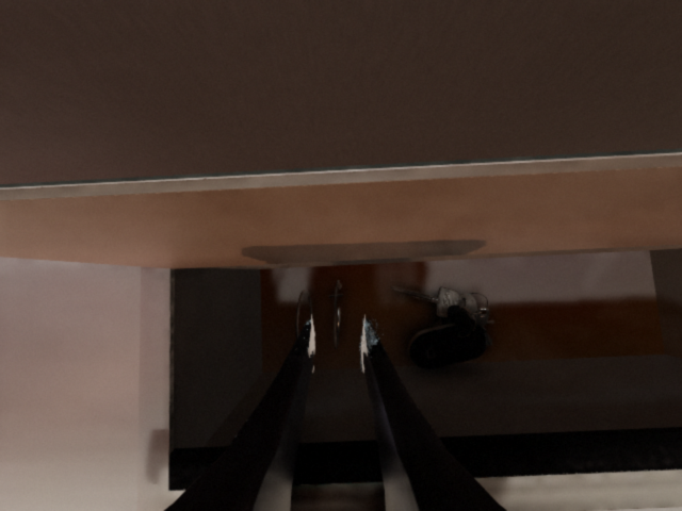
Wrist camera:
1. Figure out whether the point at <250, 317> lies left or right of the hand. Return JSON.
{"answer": "left"}
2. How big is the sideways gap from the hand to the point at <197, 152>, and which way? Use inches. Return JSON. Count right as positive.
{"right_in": -1.7}
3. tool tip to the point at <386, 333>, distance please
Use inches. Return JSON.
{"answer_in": 4.1}
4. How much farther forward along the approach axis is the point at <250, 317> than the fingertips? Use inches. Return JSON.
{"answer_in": 1.6}
